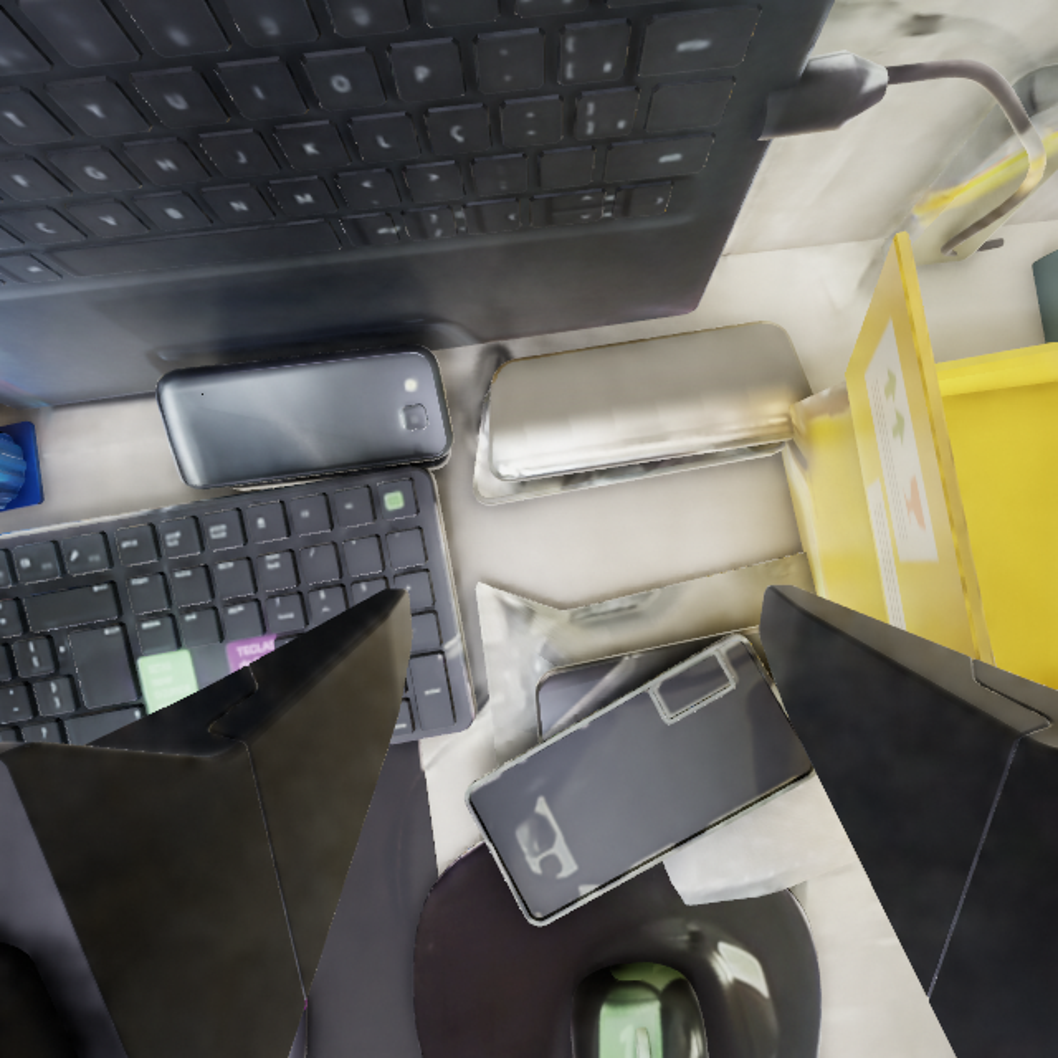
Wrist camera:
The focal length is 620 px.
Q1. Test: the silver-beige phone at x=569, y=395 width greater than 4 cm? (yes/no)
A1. yes

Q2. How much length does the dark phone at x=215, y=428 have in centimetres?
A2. 12.7

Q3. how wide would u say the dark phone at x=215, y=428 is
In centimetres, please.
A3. 5.4

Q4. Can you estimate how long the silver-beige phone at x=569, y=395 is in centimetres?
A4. 14.7

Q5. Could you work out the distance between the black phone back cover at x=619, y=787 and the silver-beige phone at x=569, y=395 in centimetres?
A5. 17.7

